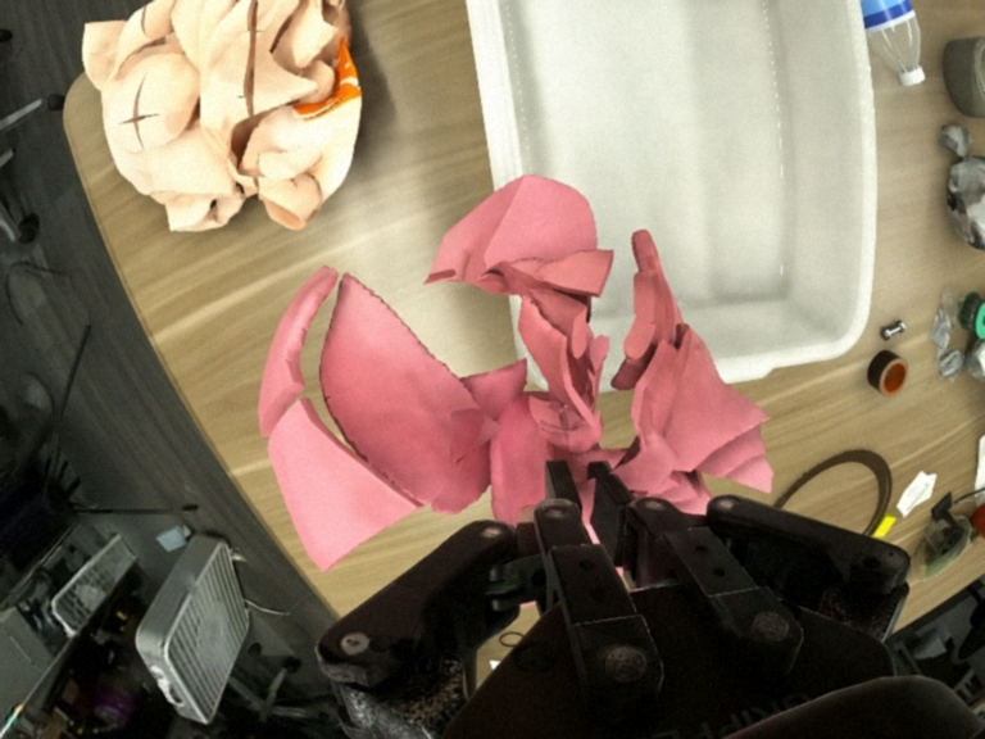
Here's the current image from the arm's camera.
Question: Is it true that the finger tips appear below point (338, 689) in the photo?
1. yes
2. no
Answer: 2.

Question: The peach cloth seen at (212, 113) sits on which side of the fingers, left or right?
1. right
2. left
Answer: 2.

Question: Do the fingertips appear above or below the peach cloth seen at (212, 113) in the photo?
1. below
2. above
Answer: 1.

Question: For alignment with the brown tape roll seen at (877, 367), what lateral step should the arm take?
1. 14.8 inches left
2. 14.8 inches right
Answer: 2.

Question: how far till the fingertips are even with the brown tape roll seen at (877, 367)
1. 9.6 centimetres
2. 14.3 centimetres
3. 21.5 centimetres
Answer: 3.

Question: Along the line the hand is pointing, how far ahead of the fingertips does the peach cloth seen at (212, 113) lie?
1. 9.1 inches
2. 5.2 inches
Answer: 2.

